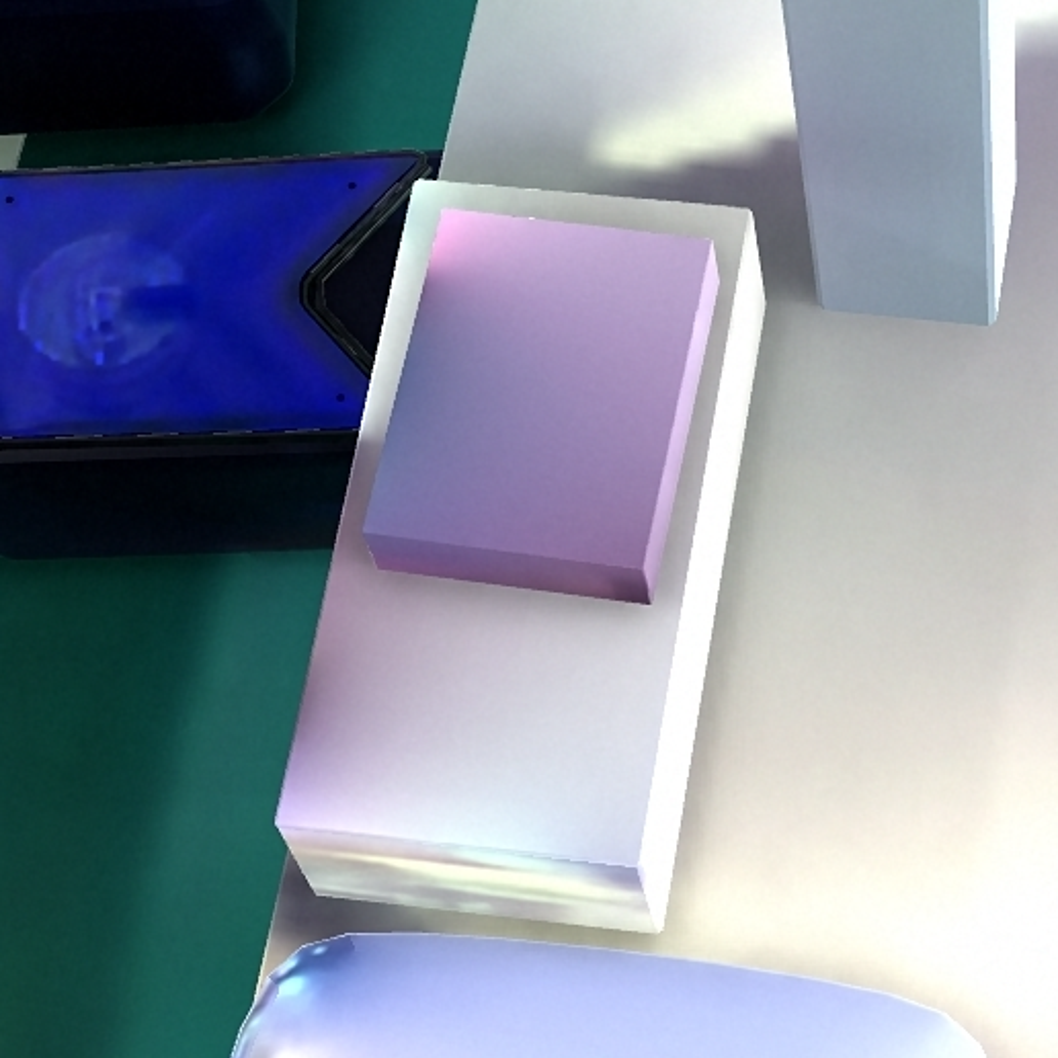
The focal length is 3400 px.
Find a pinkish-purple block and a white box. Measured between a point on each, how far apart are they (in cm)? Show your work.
Pinkish-purple block: pixel (609, 351), depth: about 84.4 cm
White box: pixel (530, 714), depth: about 82.7 cm
Gap across the image: about 9.1 cm
Depth gap = 84.4 - 82.7 = 1.7 cm
Distance = sqrt(gap across the image^2 + depth gap^2) = sqrt(9.1^2 + 1.7^2) = 9.3 cm
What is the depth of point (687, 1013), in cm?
79.0
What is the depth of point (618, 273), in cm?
85.4
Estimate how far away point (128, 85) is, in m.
1.484
